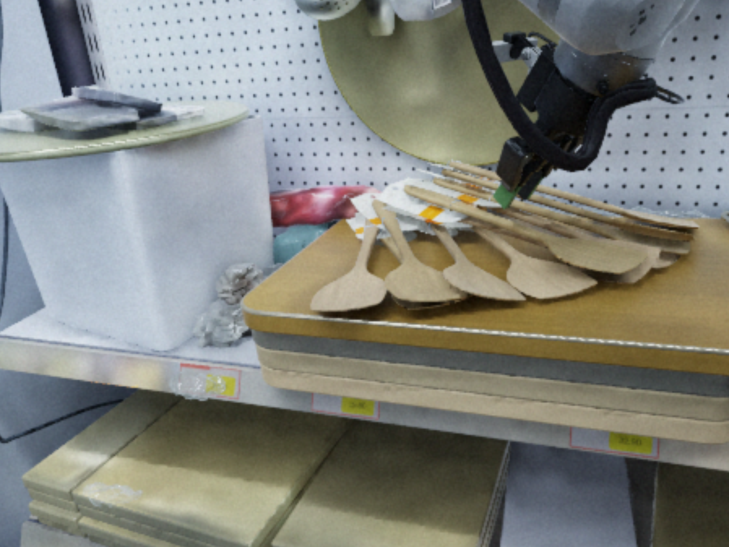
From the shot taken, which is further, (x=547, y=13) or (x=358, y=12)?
(x=358, y=12)

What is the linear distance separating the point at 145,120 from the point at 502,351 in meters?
0.54

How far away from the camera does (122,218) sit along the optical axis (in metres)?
0.81

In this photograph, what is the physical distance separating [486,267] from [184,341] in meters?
0.44

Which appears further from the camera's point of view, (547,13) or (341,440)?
(341,440)

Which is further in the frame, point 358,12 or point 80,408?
point 80,408

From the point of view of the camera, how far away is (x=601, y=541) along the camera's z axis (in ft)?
2.78

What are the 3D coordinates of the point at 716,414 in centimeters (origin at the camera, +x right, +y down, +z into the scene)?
(33.4, 13.4, 58.7)

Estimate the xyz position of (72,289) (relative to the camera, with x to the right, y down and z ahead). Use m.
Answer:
(-0.429, 0.024, 0.949)

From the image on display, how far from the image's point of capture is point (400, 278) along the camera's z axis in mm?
709

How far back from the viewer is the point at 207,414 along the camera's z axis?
3.697 ft

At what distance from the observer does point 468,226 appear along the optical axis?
851 mm

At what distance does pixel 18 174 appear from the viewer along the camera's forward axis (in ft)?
2.95

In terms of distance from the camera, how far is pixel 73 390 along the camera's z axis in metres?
1.25

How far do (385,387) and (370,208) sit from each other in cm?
33.0

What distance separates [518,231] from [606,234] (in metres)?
0.11

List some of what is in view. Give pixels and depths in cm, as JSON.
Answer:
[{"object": "flat board", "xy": [288, 359], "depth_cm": 74.6}]

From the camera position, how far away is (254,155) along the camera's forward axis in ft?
3.14
